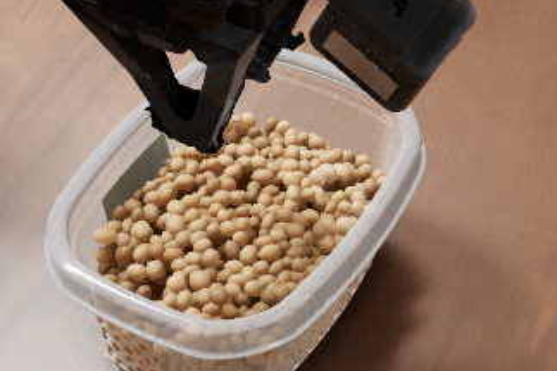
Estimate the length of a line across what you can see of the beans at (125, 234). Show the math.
Physical span ~ 4.8 cm
Endpoints: (97, 262), (176, 186)
Span in the image = sqrt((176 - 97)**2 + (262 - 186)**2) = 110 px
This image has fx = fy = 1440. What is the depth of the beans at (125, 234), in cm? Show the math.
Distance = focal length * physical span / span in the image = 1440 * 4.8 / 110 = 62.8 cm
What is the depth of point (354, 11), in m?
0.456
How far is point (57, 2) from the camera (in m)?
0.767
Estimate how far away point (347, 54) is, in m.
0.472
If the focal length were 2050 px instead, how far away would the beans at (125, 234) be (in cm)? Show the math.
Distance = focal length * physical span / span in the image = 2050 * 4.8 / 110 = 89.5 cm
